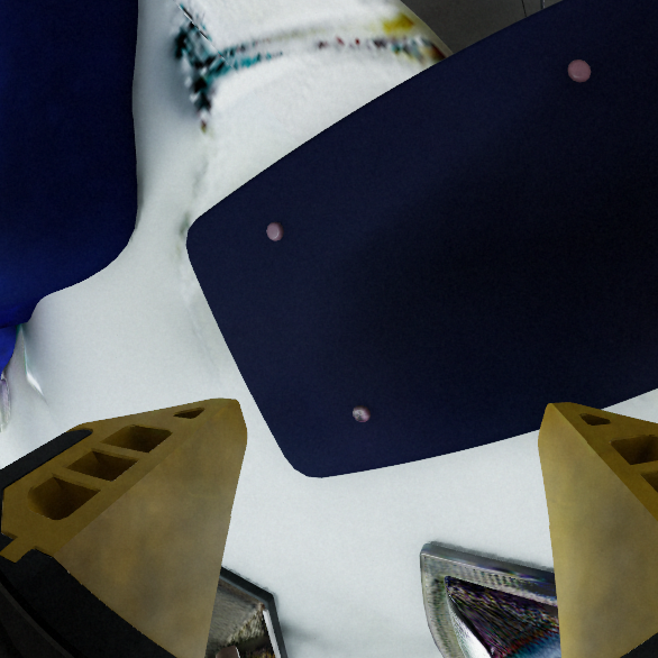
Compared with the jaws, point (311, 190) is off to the left.
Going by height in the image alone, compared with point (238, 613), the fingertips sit higher.
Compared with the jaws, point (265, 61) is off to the left.
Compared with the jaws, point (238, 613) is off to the left.
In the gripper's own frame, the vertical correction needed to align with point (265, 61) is 7.6 cm up.
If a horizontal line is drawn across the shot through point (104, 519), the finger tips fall above it.
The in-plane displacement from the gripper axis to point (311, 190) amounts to 2.8 cm left and 3.3 cm up.
